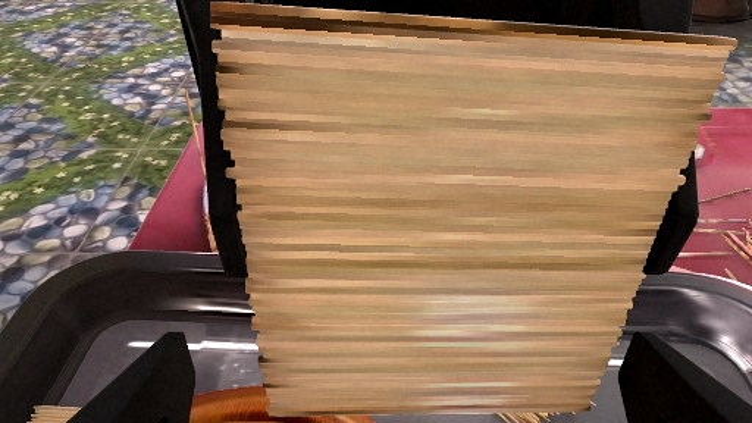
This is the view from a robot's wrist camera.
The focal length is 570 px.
Is the spot at (707, 281) to the gripper's left or to its right?
Right
In which lateral direction, left or right, does the spot at (238, 290) sit relative to the gripper?
Left
Say how far the tool tip is from the spot at (203, 301). (Unit: m)
~0.16 metres
Quick one: depth of the spot at (238, 290) (m)?
~0.25 metres
